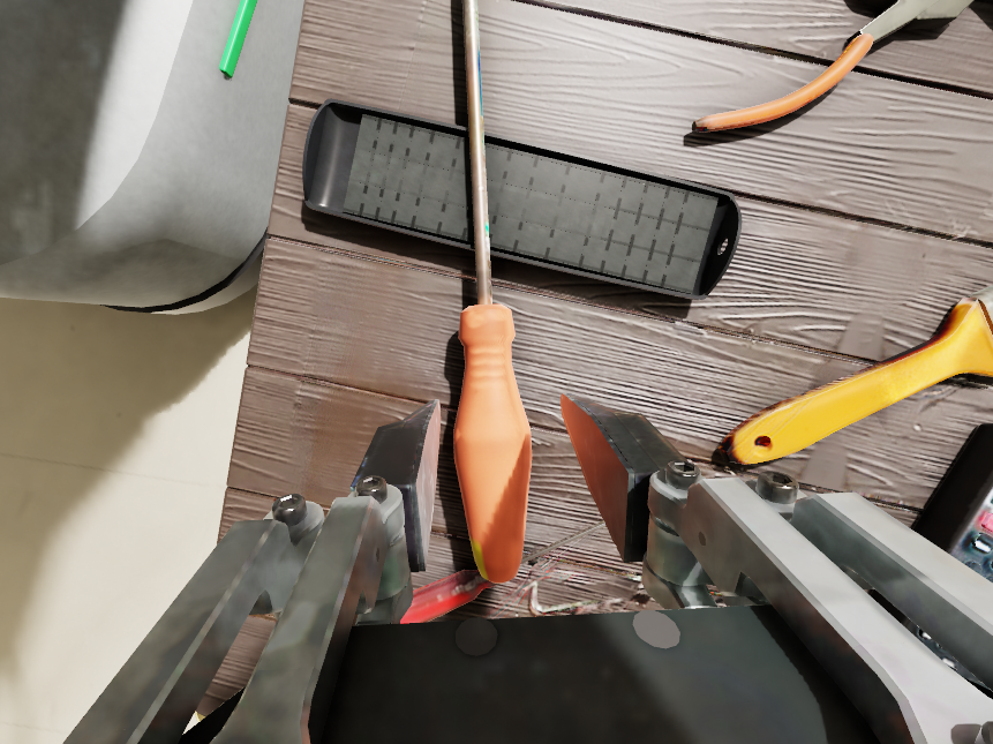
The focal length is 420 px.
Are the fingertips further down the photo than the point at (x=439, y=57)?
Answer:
Yes.
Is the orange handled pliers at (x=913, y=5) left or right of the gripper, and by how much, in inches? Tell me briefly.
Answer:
Estimate: 6.2in to the right.
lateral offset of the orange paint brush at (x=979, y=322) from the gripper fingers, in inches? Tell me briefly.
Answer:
7.6in to the right, more or less.
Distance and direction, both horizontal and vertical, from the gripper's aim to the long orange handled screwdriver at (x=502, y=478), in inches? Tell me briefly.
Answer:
Correction is 0.1in to the right and 1.2in down.
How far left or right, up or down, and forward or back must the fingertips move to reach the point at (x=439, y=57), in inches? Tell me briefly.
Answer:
0.9in to the left, 4.8in up and 2.8in forward to get there.
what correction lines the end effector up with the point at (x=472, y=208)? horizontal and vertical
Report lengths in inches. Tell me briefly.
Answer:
Translate 0.4in to the left and 2.5in up.
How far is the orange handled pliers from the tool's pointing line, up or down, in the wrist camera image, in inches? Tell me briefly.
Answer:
5.4in up in the tool frame.
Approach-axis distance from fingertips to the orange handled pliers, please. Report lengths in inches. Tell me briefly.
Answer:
Roughly 2.6in ahead of the tips.
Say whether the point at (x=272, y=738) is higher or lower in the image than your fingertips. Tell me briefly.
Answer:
The point at (x=272, y=738) is lower in the image.
